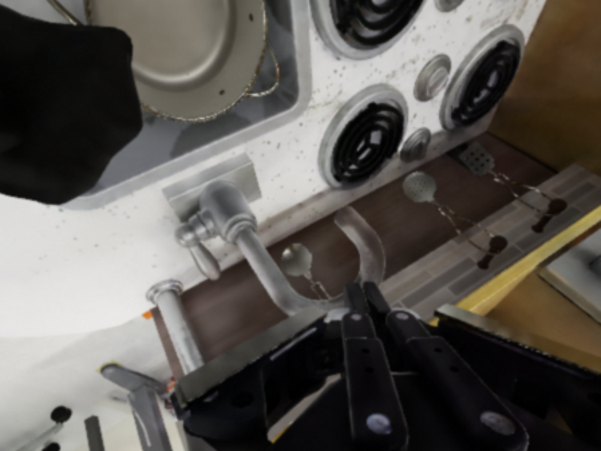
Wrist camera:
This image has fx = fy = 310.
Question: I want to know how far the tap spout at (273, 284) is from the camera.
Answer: 24.9 centimetres.

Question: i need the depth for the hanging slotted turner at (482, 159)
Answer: 43.5 centimetres.

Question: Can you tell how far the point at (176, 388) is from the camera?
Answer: 7.6 centimetres.

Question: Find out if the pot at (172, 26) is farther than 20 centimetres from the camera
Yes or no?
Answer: Yes.

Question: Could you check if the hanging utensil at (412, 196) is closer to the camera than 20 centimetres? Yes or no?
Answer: No.

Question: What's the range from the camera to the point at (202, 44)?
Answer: 31.7 centimetres.

